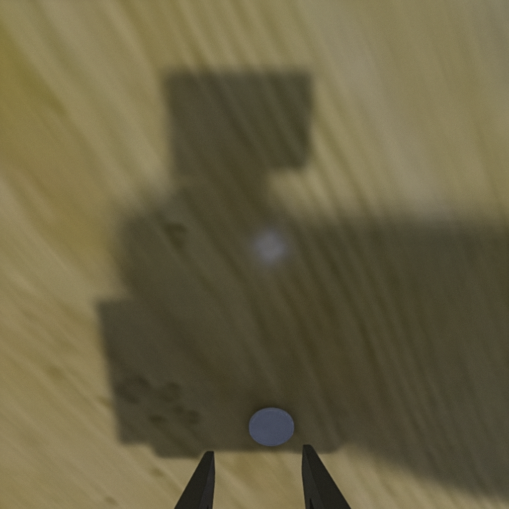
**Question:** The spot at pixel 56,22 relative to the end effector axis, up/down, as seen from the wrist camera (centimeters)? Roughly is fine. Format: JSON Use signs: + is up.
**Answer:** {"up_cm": 15}

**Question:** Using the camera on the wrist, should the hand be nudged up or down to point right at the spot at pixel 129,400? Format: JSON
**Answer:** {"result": "up"}

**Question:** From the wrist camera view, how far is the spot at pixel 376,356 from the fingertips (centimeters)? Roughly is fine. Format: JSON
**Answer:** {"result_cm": 6}

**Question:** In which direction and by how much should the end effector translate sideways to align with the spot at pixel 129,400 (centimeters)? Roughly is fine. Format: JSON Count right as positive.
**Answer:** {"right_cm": -6}

